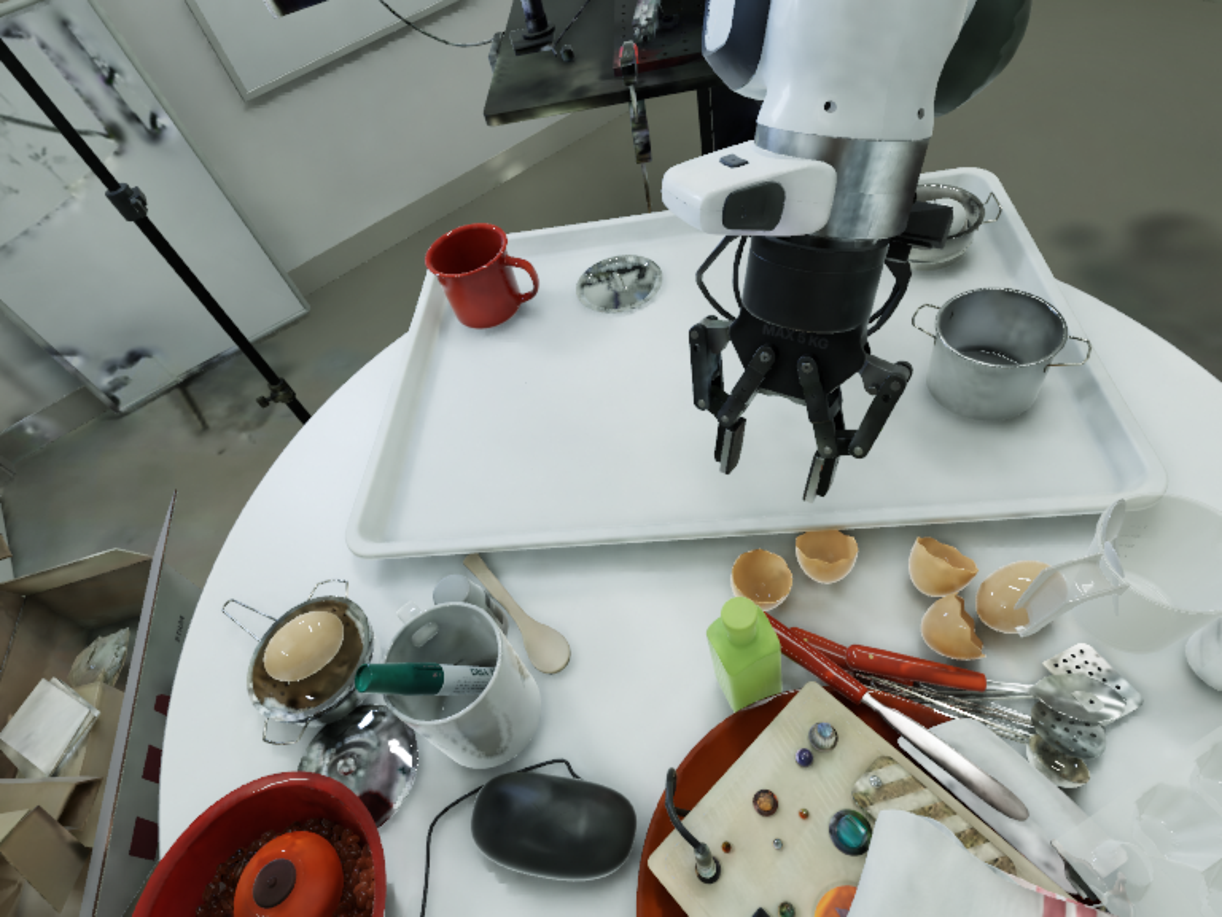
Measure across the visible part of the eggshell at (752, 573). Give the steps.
Real size ≈ 4.5 cm
Edge pixels: (733, 563), (789, 593)
Size in pixels = √((789 - 733)² + (593 - 563)²) = 64 px
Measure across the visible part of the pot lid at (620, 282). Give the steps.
Real size ≈ 9.9 cm
Edge pixels: (577, 297), (660, 270)
Size in pixels = √((660 - 577)² + (297 - 270)²) = 87 px
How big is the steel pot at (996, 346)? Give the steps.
Real size ≈ 10.9 cm
Edge pixels: (985, 288), (1023, 410)
Size in pixels = √((1023 - 985)² + (410 - 288)²) = 128 px
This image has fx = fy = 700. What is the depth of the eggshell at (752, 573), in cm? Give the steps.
Distance from the camera = focal length × real size / size in pixels = 700 × 4.5 / 64 = 49.2 cm
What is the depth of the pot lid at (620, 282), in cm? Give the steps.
Distance from the camera = focal length × real size / size in pixels = 700 × 9.9 / 87 = 79.7 cm
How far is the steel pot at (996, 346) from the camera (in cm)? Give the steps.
Distance from the camera = focal length × real size / size in pixels = 700 × 10.9 / 128 = 59.6 cm
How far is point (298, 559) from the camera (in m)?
0.644
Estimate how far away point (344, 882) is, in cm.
45.4
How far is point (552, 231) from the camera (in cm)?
84.2
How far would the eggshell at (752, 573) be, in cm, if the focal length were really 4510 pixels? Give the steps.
Distance from the camera = focal length × real size / size in pixels = 4510 × 4.5 / 64 = 317.1 cm
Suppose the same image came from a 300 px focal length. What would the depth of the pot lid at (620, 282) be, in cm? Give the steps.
Distance from the camera = focal length × real size / size in pixels = 300 × 9.9 / 87 = 34.1 cm
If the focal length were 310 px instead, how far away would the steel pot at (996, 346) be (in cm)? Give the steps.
Distance from the camera = focal length × real size / size in pixels = 310 × 10.9 / 128 = 26.4 cm
